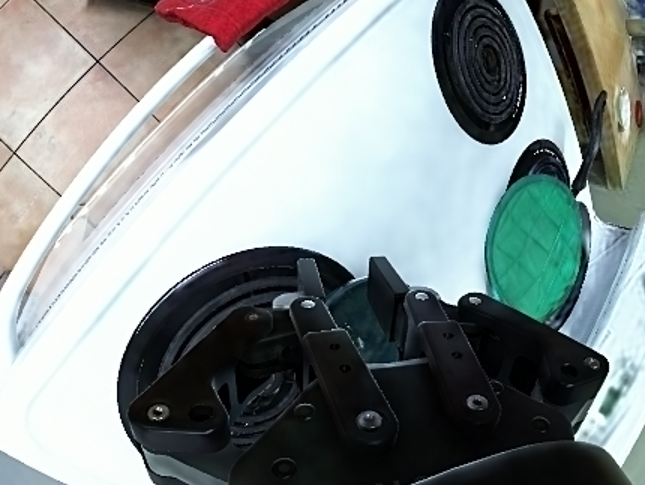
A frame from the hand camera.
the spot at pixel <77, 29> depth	32.8 inches
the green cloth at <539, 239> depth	17.7 inches
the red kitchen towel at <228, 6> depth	11.6 inches
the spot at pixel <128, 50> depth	36.7 inches
